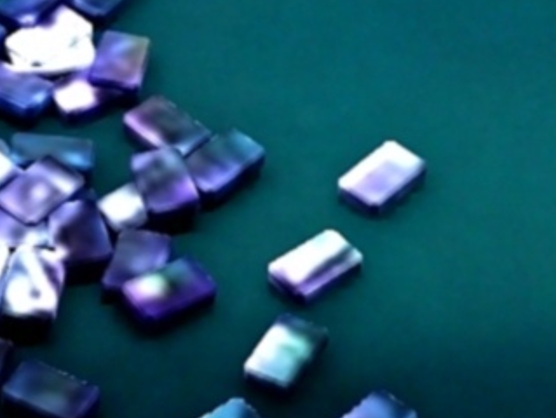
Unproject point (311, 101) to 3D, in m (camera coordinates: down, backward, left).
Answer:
(-0.018, -0.591, -0.005)

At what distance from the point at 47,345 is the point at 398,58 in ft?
0.282

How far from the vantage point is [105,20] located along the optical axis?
1.976ft

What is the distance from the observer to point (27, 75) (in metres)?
0.590

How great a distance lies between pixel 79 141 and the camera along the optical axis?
0.579m

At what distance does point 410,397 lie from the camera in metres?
0.546

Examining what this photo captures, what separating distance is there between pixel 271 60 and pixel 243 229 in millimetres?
40

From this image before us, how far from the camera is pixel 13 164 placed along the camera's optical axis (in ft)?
1.879

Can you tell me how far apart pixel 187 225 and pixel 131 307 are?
23 millimetres

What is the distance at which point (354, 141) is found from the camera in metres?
0.585

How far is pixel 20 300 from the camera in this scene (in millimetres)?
552

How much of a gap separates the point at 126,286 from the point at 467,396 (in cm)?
5.6

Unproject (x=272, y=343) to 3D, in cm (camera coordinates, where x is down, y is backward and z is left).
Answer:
(2.1, -54.9, 0.1)

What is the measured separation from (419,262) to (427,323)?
0.043ft

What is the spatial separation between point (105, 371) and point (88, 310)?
0.013m

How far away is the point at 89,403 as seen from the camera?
541 millimetres

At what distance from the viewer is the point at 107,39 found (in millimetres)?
595

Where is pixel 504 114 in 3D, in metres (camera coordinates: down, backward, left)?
(-0.016, -0.590, -0.037)
